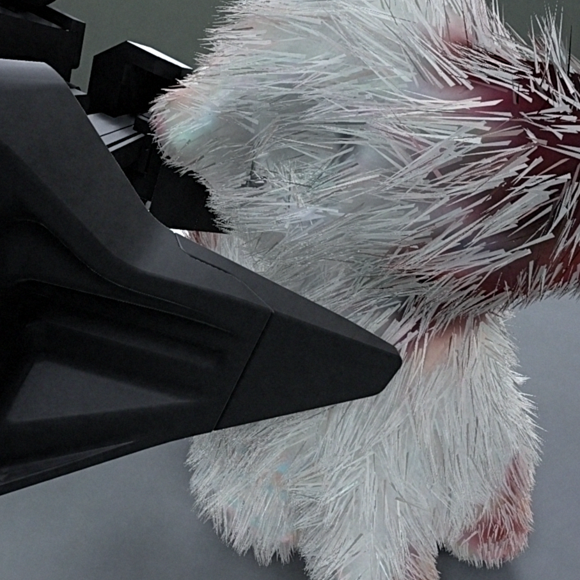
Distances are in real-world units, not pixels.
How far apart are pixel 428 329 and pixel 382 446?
3.6 cm

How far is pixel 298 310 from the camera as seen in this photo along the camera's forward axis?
0.063m

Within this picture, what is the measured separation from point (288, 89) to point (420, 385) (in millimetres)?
76

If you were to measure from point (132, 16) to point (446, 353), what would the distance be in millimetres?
1663

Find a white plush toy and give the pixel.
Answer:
(355, 84)

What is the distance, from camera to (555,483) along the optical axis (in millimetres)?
188

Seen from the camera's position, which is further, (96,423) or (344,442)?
(344,442)

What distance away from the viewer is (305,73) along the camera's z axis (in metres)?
0.076

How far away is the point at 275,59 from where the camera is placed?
0.240ft

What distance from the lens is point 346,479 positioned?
10.4 centimetres

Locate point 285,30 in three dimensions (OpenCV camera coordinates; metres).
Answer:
(-0.001, -0.050, 0.073)

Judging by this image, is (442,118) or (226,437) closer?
(442,118)

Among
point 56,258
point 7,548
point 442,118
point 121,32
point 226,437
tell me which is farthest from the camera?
point 121,32

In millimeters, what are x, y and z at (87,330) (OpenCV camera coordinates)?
(-30, 6, 56)

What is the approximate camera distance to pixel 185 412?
63 mm

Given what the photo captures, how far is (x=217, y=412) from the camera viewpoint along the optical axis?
0.215ft

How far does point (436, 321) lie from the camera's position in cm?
9.1

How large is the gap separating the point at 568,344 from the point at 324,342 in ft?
1.051
